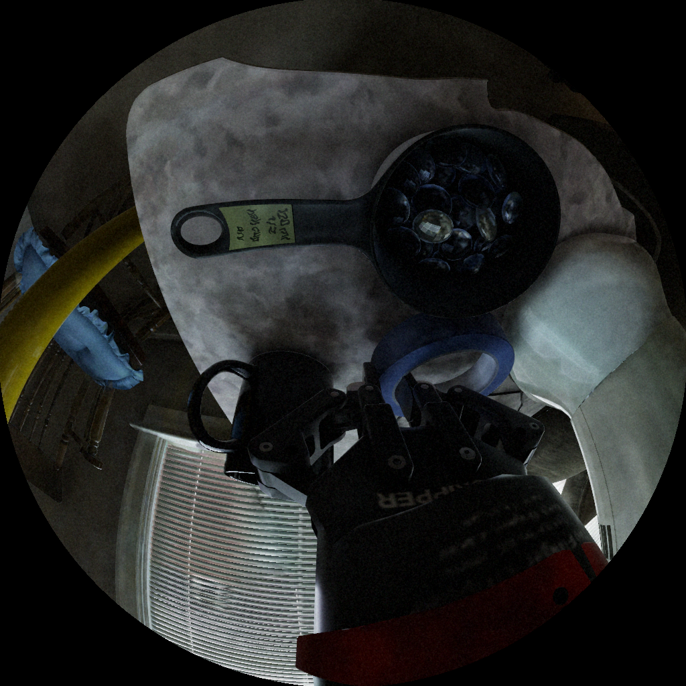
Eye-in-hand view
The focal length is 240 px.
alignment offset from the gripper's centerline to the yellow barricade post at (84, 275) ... left by 0.316 m and up by 0.102 m
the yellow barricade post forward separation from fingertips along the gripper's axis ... 0.009 m
